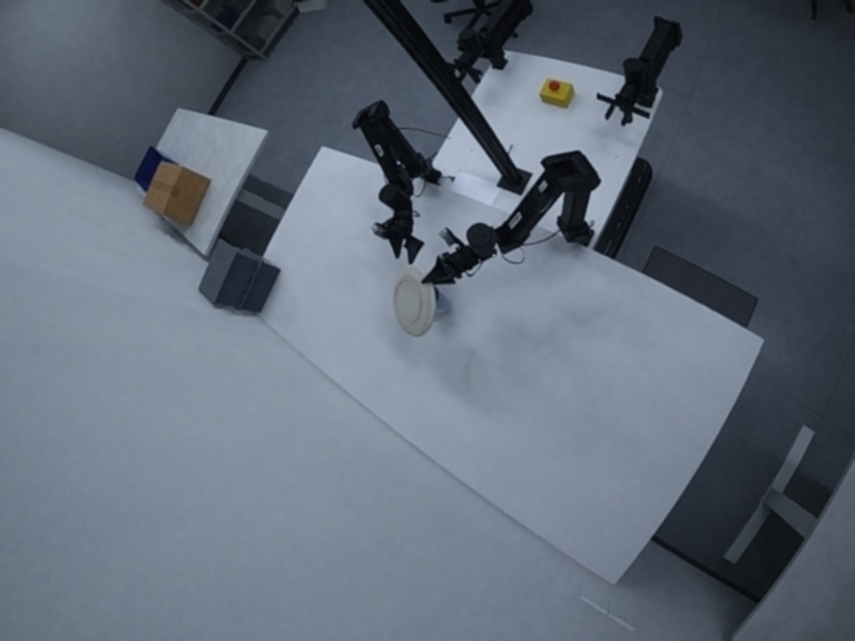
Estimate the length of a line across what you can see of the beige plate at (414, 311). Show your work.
Actual span ≈ 19.3 cm
Edge pixels: (414, 264), (414, 337)
Span in pixels = 337 - 264 = 73 px
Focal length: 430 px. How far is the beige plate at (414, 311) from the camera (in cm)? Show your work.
Distance from the camera = focal length * actual span / span in pixels = 430 * 19.3 / 73 = 113.7 cm
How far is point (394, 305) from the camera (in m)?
1.209
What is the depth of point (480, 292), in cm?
133.1
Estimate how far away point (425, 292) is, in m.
1.094
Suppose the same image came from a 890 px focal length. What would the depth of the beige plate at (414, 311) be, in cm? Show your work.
Distance from the camera = focal length * actual span / span in pixels = 890 * 19.3 / 73 = 235.3 cm
